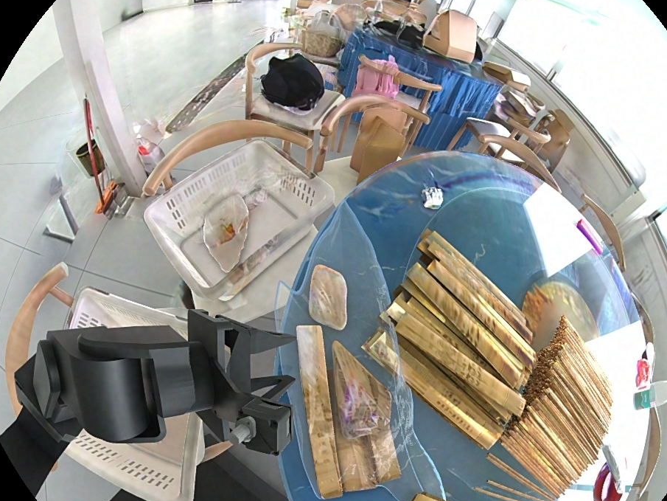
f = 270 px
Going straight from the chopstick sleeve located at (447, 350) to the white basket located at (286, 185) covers 692 mm.
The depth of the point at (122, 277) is 1106 mm.
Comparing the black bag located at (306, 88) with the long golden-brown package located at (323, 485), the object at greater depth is the black bag.
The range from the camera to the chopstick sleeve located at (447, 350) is 342 mm.
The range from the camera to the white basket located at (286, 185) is 850 mm.
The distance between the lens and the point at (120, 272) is 1114 mm.
